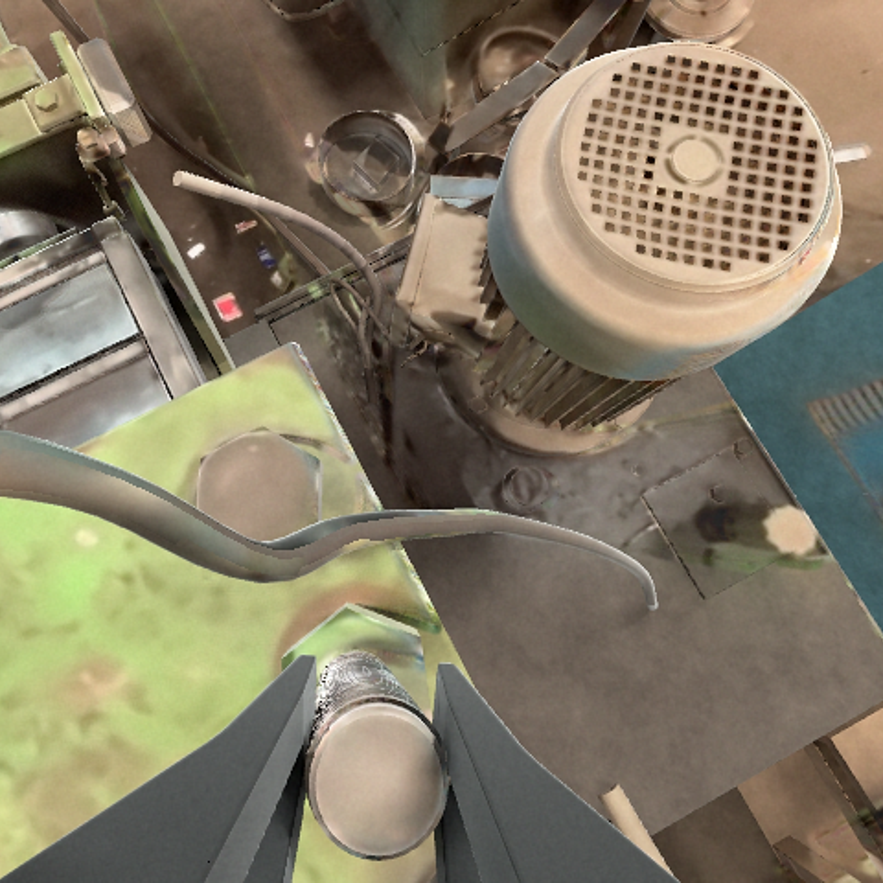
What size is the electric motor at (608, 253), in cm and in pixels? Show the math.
Physical size ~ 38.1 cm
Edge pixels: (445, 393), (798, 91)
Apparent size = sqrt((798 - 445)**2 + (393 - 91)**2) = 465 px
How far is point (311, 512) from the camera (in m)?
0.181
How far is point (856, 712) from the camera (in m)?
0.624
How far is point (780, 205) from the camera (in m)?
0.360
